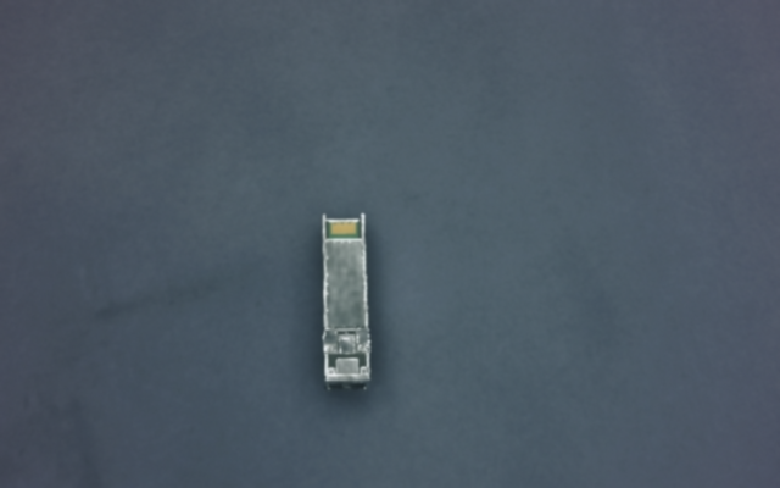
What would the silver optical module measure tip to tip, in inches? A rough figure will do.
About 2 inches, I think.
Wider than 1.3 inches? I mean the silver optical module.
no
